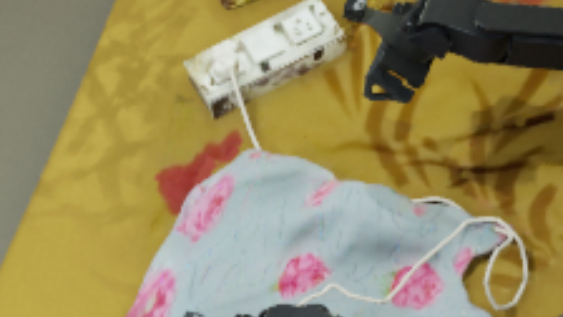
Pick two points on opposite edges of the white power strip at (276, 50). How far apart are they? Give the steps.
True span ~ 22.3 cm
Endpoints: (196, 92), (336, 20)
Apparent span = sqrt((336 - 196)**2 + (92 - 20)**2) = 157 px
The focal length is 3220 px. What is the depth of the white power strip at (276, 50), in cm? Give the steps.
Depth = focal length * true span / apparent span = 3220 * 22.3 / 157 = 457.4 cm
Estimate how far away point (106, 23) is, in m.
4.697
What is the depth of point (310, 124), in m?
4.527
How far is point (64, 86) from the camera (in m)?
4.661
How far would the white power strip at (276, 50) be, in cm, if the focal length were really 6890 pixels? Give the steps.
Depth = focal length * true span / apparent span = 6890 * 22.3 / 157 = 978.6 cm
